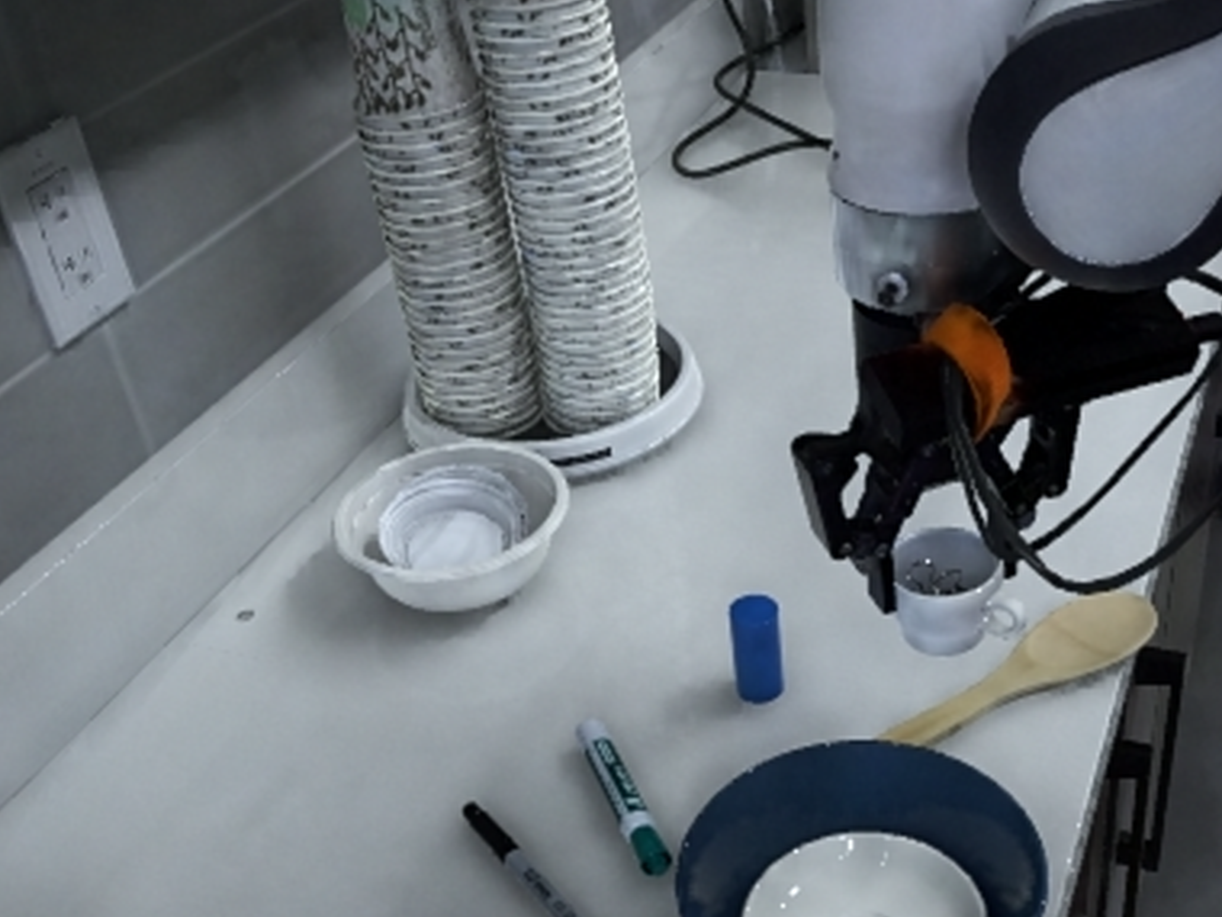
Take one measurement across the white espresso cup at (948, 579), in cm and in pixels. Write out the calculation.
True size ≈ 6.8 cm
Edges: (931, 527), (972, 649)
Apparent size = √((972 - 931)² + (649 - 527)²) = 129 px
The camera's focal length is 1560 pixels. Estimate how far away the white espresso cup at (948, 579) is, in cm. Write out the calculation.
Depth = focal length × true size / apparent size = 1560 × 6.8 / 129 = 82.2 cm
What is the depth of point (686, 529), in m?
1.082
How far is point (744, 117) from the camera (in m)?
1.690
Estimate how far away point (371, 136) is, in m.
1.031
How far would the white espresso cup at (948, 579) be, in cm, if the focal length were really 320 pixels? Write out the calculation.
Depth = focal length × true size / apparent size = 320 × 6.8 / 129 = 16.9 cm
